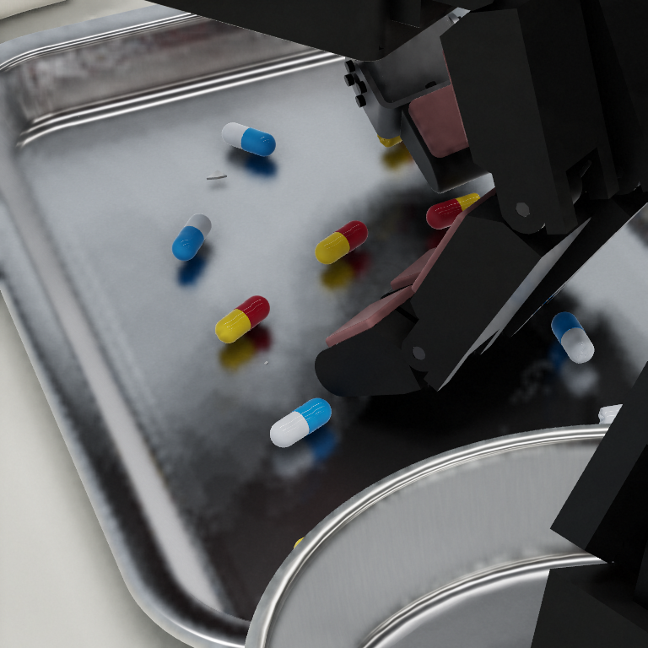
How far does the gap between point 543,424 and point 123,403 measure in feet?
0.38

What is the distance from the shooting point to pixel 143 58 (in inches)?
29.62

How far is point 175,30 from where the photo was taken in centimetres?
75.4

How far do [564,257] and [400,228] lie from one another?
0.10 meters

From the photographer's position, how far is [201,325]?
2.157 ft

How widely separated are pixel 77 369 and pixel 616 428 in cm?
36.2

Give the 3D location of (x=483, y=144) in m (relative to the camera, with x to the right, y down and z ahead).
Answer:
(0.038, -0.043, 0.551)

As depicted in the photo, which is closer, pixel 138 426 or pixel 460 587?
pixel 460 587

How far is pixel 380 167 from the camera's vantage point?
2.350ft

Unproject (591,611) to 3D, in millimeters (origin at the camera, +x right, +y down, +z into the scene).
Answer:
(30, 32, 257)

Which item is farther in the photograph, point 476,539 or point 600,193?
point 600,193

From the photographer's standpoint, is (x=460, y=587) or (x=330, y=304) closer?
(x=460, y=587)

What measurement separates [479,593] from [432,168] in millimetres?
312

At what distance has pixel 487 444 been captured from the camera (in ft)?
1.26

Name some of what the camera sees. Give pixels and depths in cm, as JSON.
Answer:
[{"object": "blue white capsule", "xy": [303, 427], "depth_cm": 60.9}, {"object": "red yellow capsule", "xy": [224, 331], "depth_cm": 64.4}]

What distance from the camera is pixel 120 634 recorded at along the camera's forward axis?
561mm

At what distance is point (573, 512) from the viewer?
0.26 meters

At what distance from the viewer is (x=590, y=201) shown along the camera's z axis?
582mm
